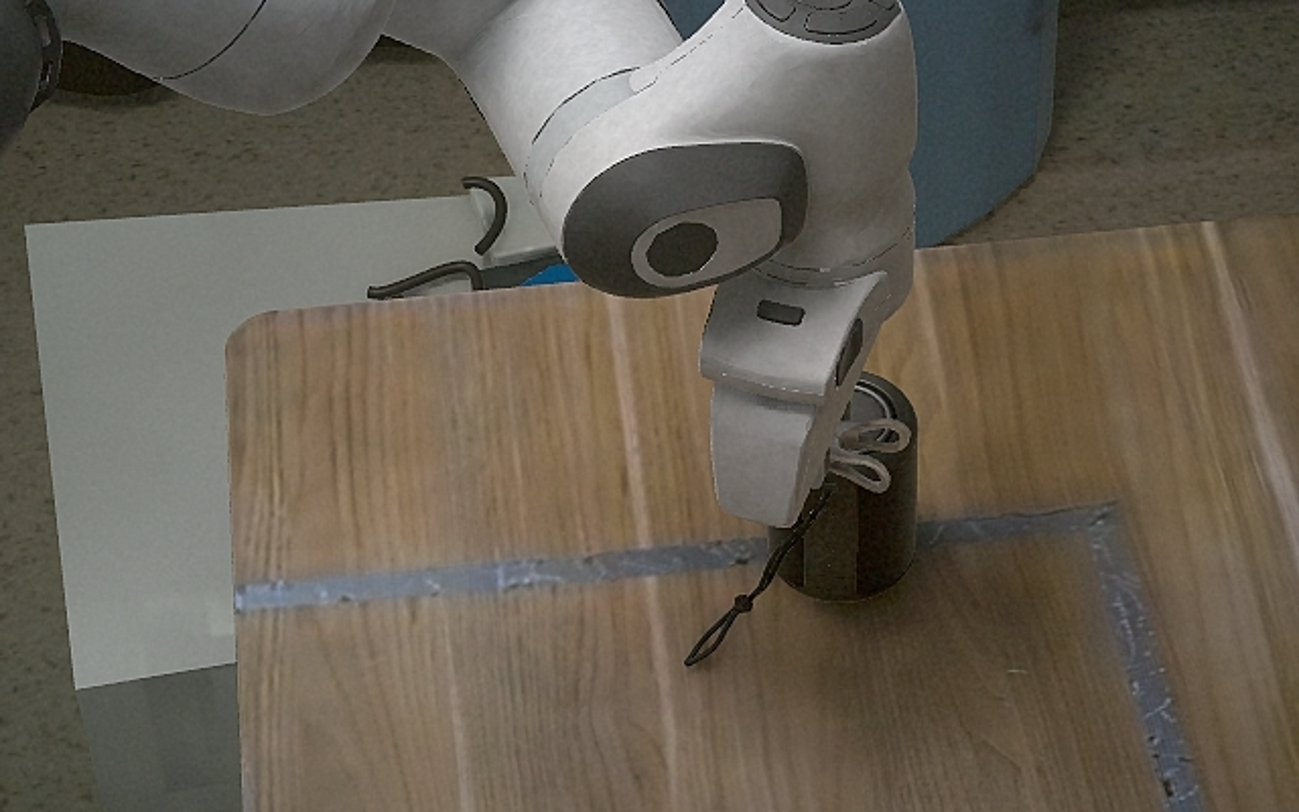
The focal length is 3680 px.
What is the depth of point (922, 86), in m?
3.21
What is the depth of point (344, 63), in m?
1.47
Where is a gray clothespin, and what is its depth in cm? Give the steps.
Pixel: (847, 431)
Edge pixels: (851, 481), (880, 418)
Size in the image = √((880 - 851)² + (481 - 418)²) = 69 px
Actual size ≈ 3.4 cm
Depth = focal length · actual size / size in the image = 3680 · 3.4 / 69 = 181.3 cm
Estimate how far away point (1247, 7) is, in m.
3.59
